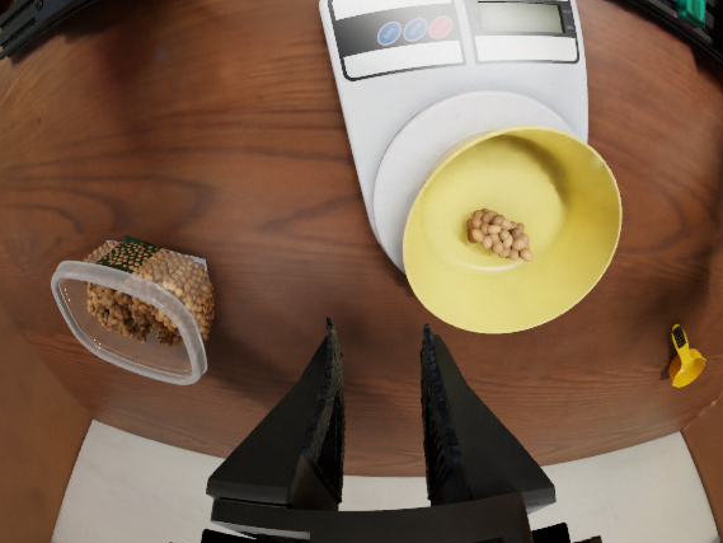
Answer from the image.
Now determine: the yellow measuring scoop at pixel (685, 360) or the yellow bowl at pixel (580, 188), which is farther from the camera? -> yellow measuring scoop
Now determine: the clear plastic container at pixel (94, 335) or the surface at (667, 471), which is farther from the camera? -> surface at (667, 471)
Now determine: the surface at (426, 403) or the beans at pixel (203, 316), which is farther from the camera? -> beans at pixel (203, 316)
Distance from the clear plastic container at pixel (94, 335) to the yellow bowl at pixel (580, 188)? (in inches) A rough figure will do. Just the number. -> 17
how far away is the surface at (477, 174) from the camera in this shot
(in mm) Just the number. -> 170
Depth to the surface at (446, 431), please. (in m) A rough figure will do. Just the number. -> 0.08
